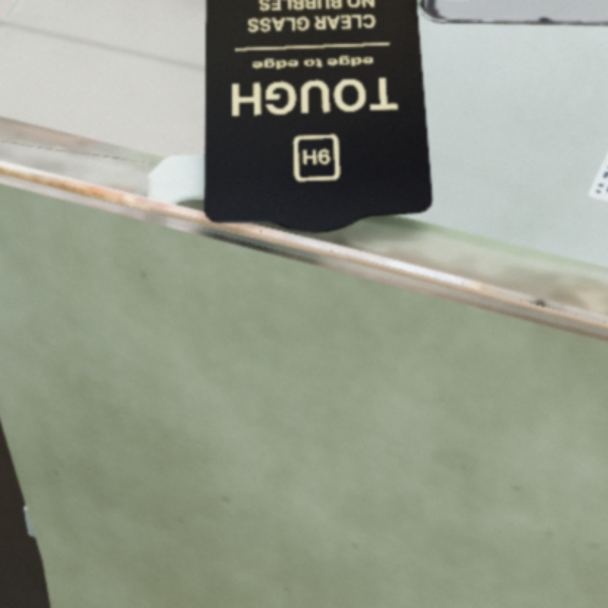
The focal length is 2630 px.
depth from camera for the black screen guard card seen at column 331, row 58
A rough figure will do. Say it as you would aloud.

eighty-six centimetres

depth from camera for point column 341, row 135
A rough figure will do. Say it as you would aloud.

eighty-four centimetres

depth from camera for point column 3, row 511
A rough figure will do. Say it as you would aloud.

one hundred seventy-three centimetres

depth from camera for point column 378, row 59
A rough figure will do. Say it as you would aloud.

eighty-six centimetres

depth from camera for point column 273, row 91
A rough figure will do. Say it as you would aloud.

eighty-five centimetres

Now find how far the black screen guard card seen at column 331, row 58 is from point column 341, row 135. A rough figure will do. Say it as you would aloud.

four centimetres

